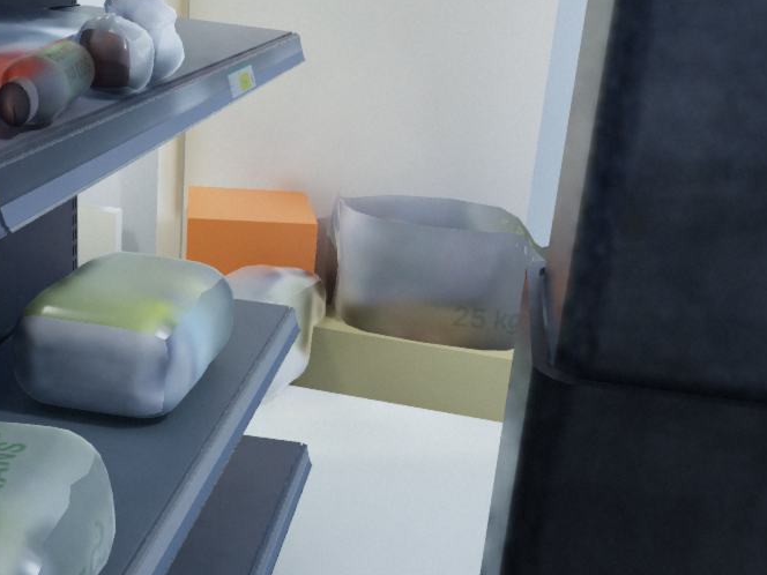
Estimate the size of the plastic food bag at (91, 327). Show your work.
Physical size: about 24.1 cm
Edges: (17, 317), (224, 347)
Size in pixels = sqrt((224 - 17)^2 + (347 - 317)^2) = 209 px
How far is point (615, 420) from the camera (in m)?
0.391
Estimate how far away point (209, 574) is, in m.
1.240
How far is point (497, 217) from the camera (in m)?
2.364
